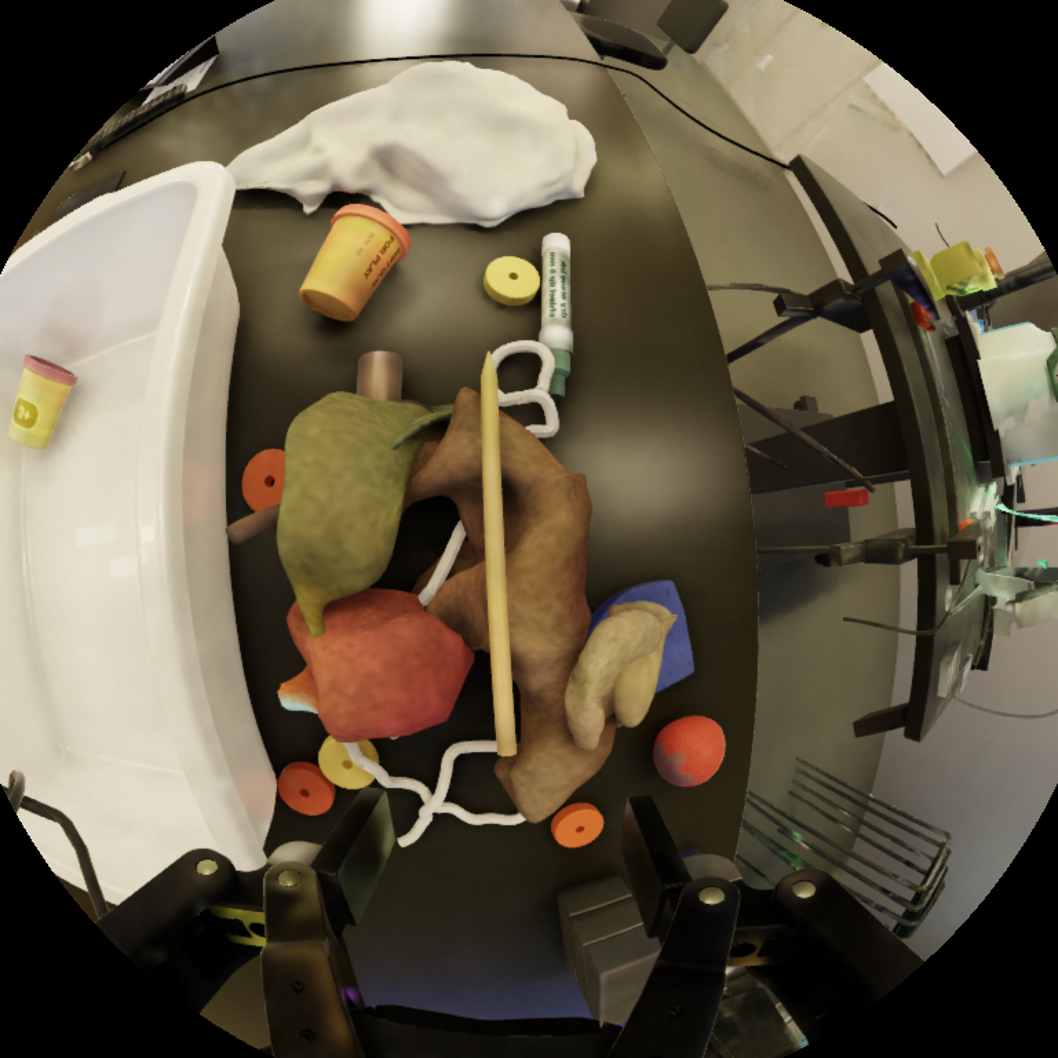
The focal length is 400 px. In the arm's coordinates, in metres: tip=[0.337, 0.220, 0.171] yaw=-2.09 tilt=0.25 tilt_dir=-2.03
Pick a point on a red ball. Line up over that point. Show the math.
Red ball: at (692, 758)
Spot straight below the gripper: (464, 685)
Error right in the image ≈ 0.128 m
Error up in the image ≈ -0.051 m
Image right, in the arm's axes = (cos(yaw), sin(yaw)) = (cos(-2.09), sin(-2.09)) = (-0.496, -0.868)
Image up, in the arm's axes = (-sin(yaw), cos(yaw)) = (0.868, -0.496)
Move = error right * image right + error up * image up = 0.128 * (-0.496, -0.868) + (-0.051) * (0.868, -0.496) = (-0.108, -0.086) m
Goal = tip + move = (0.337, 0.220) + (-0.108, -0.086) = (0.229, 0.134) m
Length of the move = sqrt((-0.108)^2 + (-0.086)^2) = 0.138 m
Lined up before the move (within 0.02 m)? 0.138 >= 0.02, so no
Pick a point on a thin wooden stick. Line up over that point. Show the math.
Thin wooden stick: at (488, 448)
Spot straight below the gripper: (464, 685)
Error right in the image ≈ 0.005 m
Error up in the image ≈ 0.119 m
Image right, in the arm's axes = (cos(yaw), sin(yaw)) = (cos(-2.09), sin(-2.09)) = (-0.496, -0.868)
Image up, in the arm's axes = (-sin(yaw), cos(yaw)) = (0.868, -0.496)
Move = error right * image right + error up * image up = 0.005 * (-0.496, -0.868) + 0.119 * (0.868, -0.496) = (0.101, -0.063) m
Goal = tip + move = (0.337, 0.220) + (0.101, -0.063) = (0.438, 0.157) m
Length of the move = sqrt(0.101^2 + (-0.063)^2) = 0.119 m
Lined up before the move (within 0.02 m)? 0.119 >= 0.02, so no
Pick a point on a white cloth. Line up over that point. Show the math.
White cloth: at (430, 142)
Spot straight below the gripper: (464, 685)
Error right in the image ≈ -0.042 m
Error up in the image ≈ 0.339 m
Image right, in the arm's axes = (cos(yaw), sin(yaw)) = (cos(-2.09), sin(-2.09)) = (-0.496, -0.868)
Image up, in the arm's axes = (-sin(yaw), cos(yaw)) = (0.868, -0.496)
Move = error right * image right + error up * image up = -0.042 * (-0.496, -0.868) + 0.339 * (0.868, -0.496) = (0.315, -0.132) m
Goal = tip + move = (0.337, 0.220) + (0.315, -0.132) = (0.652, 0.088) m
Length of the move = sqrt(0.315^2 + (-0.132)^2) = 0.342 m
Lined up before the move (within 0.02 m)? 0.342 >= 0.02, so no
